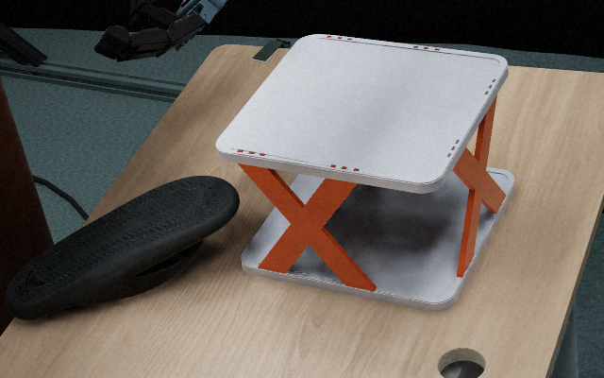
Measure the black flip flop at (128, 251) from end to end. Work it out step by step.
Physical size ≈ 28.5 cm
Opposite edges: (13, 316), (236, 191)
Apparent size = √((236 - 13)² + (316 - 191)²) = 256 px
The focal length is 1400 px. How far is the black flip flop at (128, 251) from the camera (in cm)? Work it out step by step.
Depth = focal length · physical size / apparent size = 1400 · 28.5 / 256 = 155.9 cm
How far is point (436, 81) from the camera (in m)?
1.536
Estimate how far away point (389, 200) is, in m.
1.642
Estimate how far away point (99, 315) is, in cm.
157.1
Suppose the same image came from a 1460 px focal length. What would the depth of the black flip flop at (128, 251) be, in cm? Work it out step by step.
Depth = focal length · physical size / apparent size = 1460 · 28.5 / 256 = 162.5 cm
